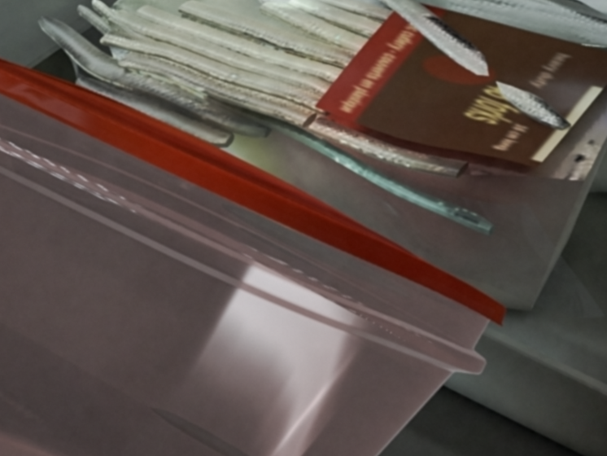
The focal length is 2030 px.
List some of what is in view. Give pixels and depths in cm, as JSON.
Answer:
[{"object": "thin white stick", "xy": [423, 24], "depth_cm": 63.5}]

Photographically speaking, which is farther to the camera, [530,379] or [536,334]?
[536,334]

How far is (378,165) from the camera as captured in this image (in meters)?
0.597

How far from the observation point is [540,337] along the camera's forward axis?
611 millimetres

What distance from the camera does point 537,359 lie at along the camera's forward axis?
1.833 feet

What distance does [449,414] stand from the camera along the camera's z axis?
0.589 m

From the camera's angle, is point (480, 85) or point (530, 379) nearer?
point (530, 379)

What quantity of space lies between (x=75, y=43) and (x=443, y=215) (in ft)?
0.484

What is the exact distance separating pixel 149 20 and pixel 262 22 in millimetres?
37

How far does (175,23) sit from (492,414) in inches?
6.63

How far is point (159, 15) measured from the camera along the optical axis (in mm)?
661

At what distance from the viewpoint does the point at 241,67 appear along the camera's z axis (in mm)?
634

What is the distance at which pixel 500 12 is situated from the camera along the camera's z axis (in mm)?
651

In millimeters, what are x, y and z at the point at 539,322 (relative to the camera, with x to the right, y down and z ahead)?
(71, 29, 616)

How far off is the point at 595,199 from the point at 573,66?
6.4cm

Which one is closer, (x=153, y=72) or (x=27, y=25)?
(x=153, y=72)

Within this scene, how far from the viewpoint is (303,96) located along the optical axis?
61.4 centimetres

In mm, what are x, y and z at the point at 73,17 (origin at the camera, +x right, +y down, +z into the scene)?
(-94, -86, 827)
